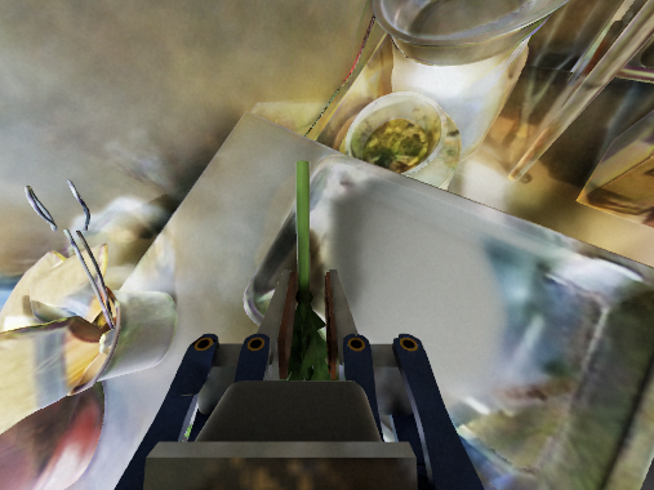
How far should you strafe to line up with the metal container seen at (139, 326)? left: 27.0 cm
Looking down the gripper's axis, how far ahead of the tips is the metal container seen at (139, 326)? approximately 18.7 cm
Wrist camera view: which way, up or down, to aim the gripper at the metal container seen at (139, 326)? down
